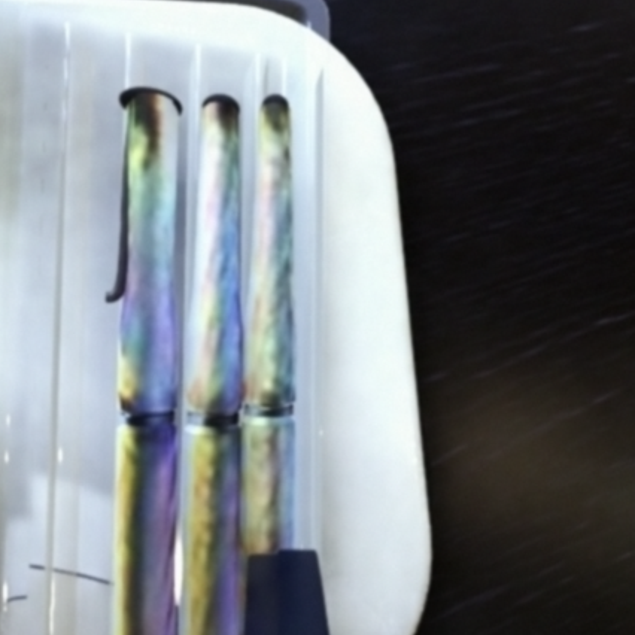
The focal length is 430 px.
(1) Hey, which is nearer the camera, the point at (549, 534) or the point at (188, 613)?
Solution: point at (188, 613)
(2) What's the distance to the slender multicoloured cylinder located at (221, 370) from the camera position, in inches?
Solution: 3.0
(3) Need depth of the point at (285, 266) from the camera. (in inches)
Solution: 3.3
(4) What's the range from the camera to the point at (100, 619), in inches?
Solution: 3.3
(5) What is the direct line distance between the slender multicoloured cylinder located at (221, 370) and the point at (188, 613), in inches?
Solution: 1.8
